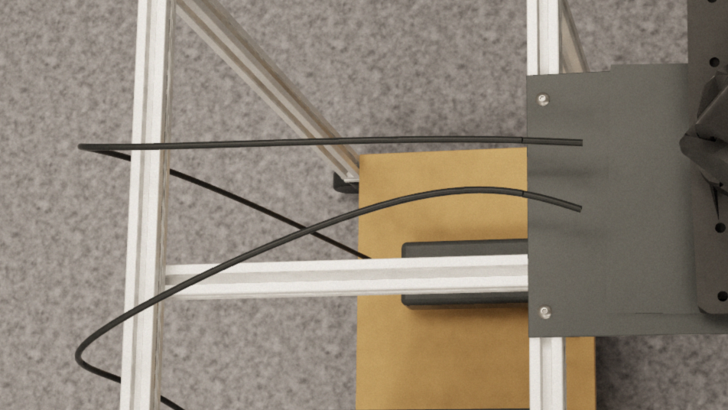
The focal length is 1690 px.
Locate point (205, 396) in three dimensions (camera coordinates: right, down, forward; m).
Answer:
(-0.161, 0.194, 1.716)

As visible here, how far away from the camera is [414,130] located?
1729mm

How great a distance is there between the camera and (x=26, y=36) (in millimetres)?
1852

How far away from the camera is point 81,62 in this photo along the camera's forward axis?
1.830m

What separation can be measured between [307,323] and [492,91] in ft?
0.988

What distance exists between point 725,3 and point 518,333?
2.023ft

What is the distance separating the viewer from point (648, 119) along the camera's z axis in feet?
3.329

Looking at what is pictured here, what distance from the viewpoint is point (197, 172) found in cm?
177.2

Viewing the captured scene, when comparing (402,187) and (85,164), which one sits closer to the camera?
(402,187)

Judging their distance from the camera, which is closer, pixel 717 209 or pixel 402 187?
pixel 717 209

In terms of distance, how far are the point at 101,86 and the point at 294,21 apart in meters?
0.222

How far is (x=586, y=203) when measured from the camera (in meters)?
1.013

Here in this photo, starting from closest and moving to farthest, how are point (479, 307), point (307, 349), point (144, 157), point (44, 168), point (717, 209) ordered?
point (717, 209)
point (144, 157)
point (479, 307)
point (307, 349)
point (44, 168)

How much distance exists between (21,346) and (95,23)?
0.358 metres

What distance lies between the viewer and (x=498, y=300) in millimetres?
1545

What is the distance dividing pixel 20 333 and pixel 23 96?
0.259 meters

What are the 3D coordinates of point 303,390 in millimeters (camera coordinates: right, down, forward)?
(-60, 186, 1695)

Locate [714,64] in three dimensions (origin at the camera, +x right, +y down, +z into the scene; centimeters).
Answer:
(20.8, -8.3, 100.3)

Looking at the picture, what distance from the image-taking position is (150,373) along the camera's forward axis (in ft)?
3.458

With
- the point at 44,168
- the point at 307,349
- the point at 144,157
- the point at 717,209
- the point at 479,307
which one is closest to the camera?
the point at 717,209

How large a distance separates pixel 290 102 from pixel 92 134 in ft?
1.523

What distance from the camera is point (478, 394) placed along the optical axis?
1566 millimetres

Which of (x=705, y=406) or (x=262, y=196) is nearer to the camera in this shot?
(x=705, y=406)
